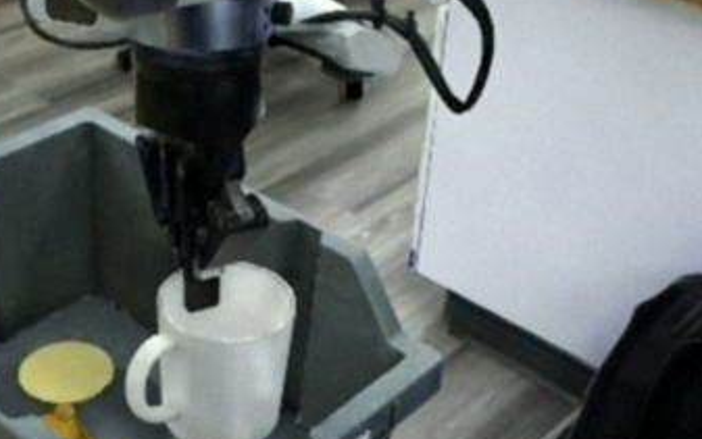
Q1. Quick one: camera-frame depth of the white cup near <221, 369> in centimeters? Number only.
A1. 67.5

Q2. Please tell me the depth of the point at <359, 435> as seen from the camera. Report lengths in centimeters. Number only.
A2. 73.3

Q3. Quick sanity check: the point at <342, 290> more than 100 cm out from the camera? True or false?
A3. False

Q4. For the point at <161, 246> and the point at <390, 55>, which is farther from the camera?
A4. point at <161, 246>

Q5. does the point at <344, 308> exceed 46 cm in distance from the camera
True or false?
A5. True

